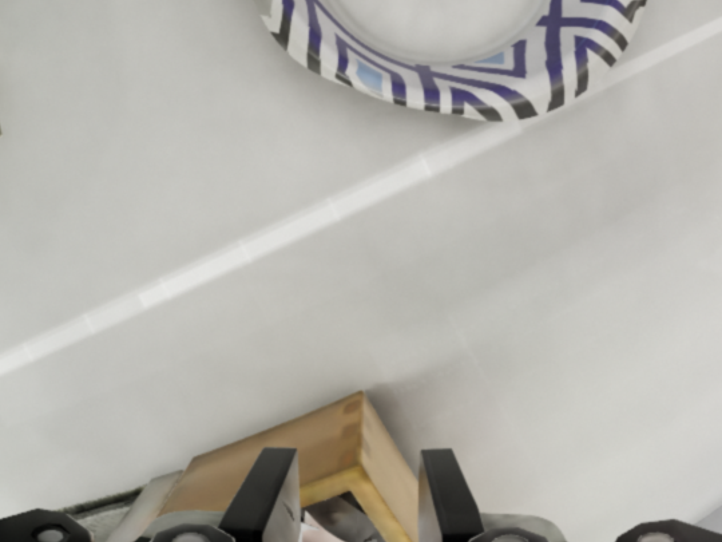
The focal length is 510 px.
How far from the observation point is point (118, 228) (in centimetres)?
20.4

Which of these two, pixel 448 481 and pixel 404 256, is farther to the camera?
pixel 404 256

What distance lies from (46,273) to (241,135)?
0.382 ft

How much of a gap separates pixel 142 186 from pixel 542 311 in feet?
0.581

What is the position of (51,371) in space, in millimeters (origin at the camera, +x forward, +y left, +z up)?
(218, 152, -55)

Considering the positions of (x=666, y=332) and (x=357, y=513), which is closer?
(x=357, y=513)

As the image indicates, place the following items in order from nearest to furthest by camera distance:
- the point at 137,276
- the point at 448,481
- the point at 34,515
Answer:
the point at 34,515 < the point at 448,481 < the point at 137,276

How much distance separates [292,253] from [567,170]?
0.388 ft

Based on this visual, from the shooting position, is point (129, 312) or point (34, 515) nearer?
point (34, 515)

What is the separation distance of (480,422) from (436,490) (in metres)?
0.146

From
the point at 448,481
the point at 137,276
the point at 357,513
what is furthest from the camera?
the point at 137,276

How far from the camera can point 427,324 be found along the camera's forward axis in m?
0.209

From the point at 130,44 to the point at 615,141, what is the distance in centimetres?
21.4

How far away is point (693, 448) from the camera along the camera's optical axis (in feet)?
0.730

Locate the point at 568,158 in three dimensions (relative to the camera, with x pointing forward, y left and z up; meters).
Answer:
(0.195, -0.086, 0.044)

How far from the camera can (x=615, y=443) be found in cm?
22.1

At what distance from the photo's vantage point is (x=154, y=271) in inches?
8.14

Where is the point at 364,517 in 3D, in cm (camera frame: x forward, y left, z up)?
(18.3, -0.1, -9.6)

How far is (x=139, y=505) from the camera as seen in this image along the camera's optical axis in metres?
0.200

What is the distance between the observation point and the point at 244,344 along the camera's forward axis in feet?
0.696

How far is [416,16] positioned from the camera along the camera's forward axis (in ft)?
0.602

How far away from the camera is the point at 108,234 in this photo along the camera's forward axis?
0.670 ft

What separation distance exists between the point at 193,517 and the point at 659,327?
21.3 cm
